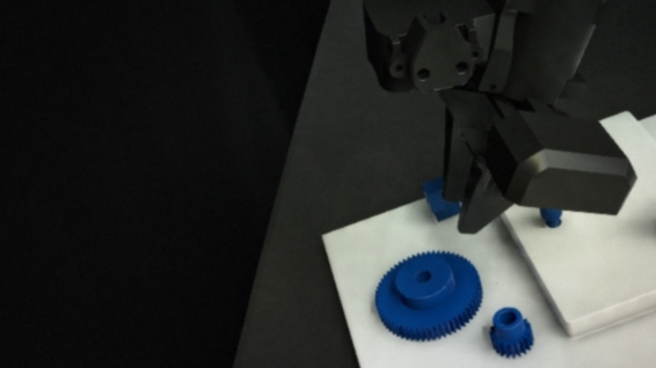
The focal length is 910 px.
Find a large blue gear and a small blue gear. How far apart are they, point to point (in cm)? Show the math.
Large blue gear: at (423, 303), depth ≈ 50.9 cm
Small blue gear: at (516, 338), depth ≈ 47.9 cm
Gap in the image plane ≈ 5.0 cm
Depth gap = 50.9 − 47.9 = 3.0 cm
Distance = √(gap in the image plane² + depth gap²) = √(5.0² + 3.0²) = 5.8 cm
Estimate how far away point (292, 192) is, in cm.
65.3
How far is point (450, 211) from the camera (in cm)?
57.6
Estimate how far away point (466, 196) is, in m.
0.489
